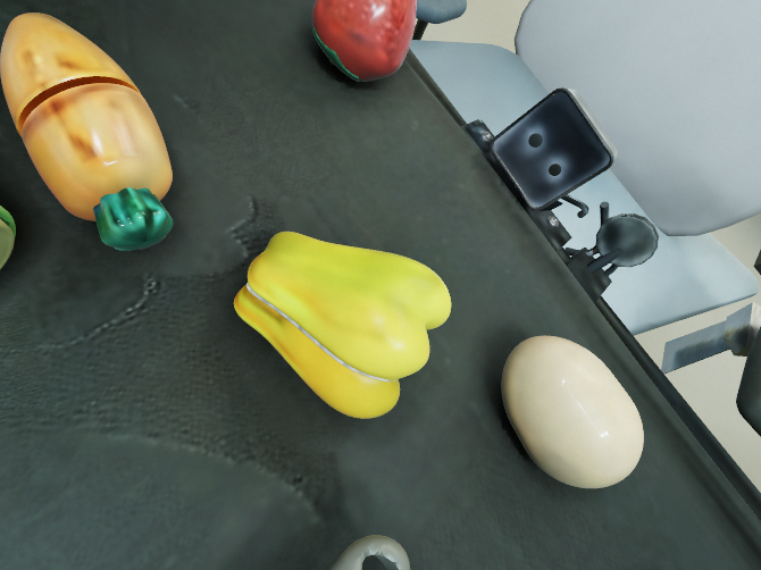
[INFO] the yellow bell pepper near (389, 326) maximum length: 5.4 cm
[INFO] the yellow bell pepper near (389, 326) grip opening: 3.2 cm
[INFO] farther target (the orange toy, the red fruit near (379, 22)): The red fruit
